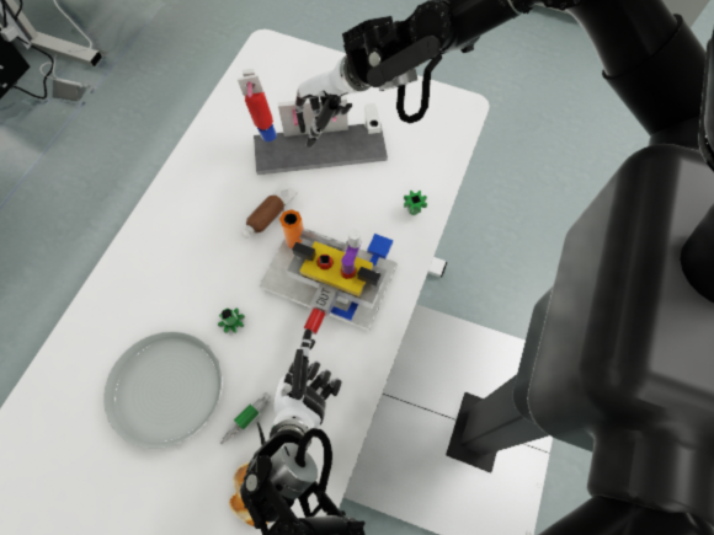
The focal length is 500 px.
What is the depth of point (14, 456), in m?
0.788
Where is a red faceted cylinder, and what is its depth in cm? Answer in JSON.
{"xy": [262, 110], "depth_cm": 89.8}
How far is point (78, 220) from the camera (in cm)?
179.5
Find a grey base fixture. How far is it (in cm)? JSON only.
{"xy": [360, 308], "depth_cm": 88.5}
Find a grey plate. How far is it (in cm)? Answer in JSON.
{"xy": [160, 372], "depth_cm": 83.4}
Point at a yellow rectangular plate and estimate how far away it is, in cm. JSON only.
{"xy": [312, 268], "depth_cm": 80.9}
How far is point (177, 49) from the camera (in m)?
2.126
